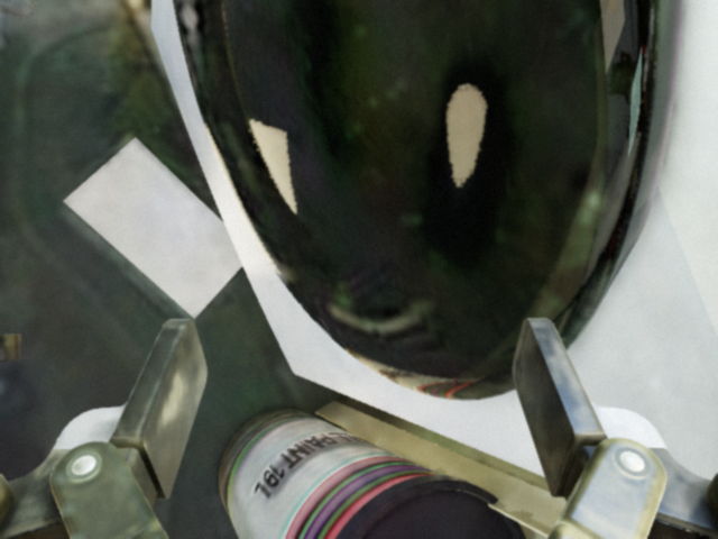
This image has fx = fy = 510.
point column 64, row 38 camera range (centimeters):
88.6
point column 160, row 521 farther than point column 691, row 422 by (centimeters):
65.2
sensor-to-point column 15, row 466 distance (centimeters):
80.1
point column 638, row 402 depth (centimeters):
24.1
lens-to-point column 674, row 136 distance (centimeters):
19.2
measured depth of point column 705, row 329 (centimeters):
21.2
